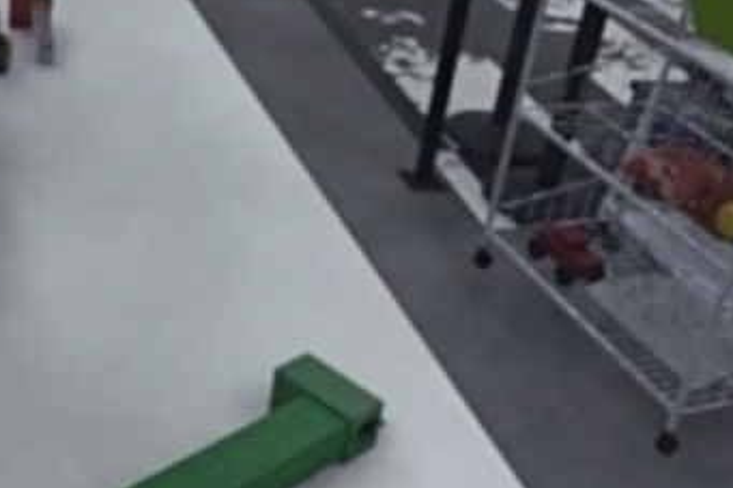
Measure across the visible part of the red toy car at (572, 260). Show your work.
Physical size ≈ 15.5 cm
Opposite edges: (539, 228), (595, 283)
Size in pixels = √((595 − 539)² + (283 − 228)²) = 78 px
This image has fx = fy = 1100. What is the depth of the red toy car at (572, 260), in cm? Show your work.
Distance = focal length × physical size ÷ size in pixels = 1100 × 15.5 ÷ 78 = 218.6 cm
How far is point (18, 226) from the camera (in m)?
0.71
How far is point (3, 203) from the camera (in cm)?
73.3
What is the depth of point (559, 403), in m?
2.04
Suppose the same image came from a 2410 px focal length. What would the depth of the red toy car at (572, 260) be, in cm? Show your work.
Distance = focal length × physical size ÷ size in pixels = 2410 × 15.5 ÷ 78 = 478.9 cm
